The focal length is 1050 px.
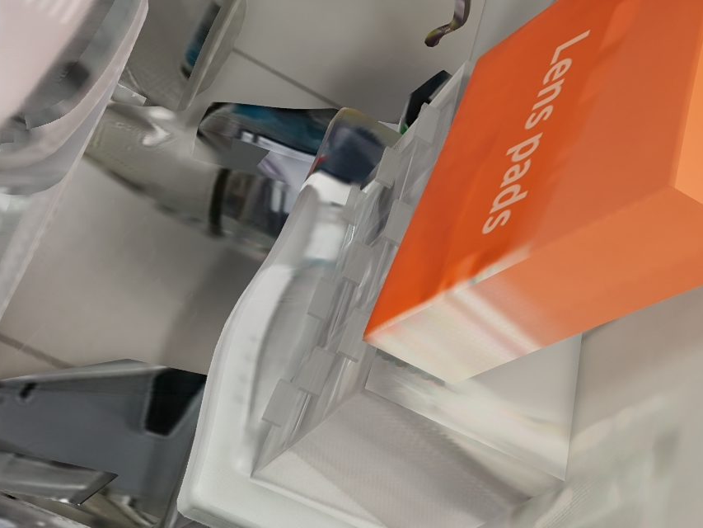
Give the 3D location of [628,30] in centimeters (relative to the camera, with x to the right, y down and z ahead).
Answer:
(10.9, -9.2, 41.1)

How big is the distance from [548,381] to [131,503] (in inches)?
9.72

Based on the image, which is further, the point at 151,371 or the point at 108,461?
the point at 151,371

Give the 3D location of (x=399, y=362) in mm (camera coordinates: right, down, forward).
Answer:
(20, 41, 438)

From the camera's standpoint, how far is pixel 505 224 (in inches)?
15.07

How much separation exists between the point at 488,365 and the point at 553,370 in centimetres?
6.8

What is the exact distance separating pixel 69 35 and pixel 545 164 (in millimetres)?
202

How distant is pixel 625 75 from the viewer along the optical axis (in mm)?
386

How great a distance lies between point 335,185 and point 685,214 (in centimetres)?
33.9

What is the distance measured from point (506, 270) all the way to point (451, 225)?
0.062 m

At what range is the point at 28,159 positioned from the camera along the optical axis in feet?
1.423

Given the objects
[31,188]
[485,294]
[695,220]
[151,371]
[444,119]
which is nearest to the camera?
[695,220]

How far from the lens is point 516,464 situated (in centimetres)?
44.3

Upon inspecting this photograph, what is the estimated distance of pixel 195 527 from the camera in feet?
1.791

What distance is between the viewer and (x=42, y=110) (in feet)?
1.376

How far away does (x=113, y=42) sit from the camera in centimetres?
45.1

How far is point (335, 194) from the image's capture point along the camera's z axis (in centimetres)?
63.5

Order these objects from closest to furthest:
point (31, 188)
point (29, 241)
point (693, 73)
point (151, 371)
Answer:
point (693, 73) → point (31, 188) → point (29, 241) → point (151, 371)

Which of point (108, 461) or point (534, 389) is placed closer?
point (534, 389)

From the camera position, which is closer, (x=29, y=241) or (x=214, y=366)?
(x=29, y=241)

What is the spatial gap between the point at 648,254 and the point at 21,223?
0.262 metres

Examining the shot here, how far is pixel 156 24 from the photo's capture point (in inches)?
26.49

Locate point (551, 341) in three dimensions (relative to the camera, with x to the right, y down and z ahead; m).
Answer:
(0.075, 0.029, 0.391)
